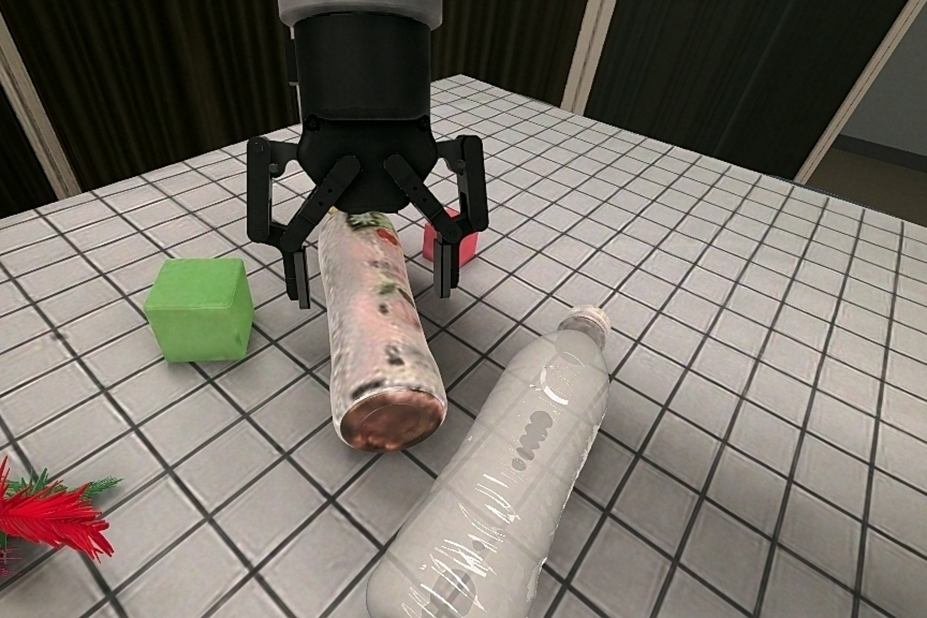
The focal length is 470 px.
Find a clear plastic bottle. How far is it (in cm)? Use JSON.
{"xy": [524, 421], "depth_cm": 22.8}
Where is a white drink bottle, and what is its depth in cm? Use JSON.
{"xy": [394, 376], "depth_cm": 23.8}
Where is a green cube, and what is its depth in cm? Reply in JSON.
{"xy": [192, 322], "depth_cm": 28.9}
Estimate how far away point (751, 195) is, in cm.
56.6
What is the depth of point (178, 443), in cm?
26.8
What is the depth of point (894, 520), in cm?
26.8
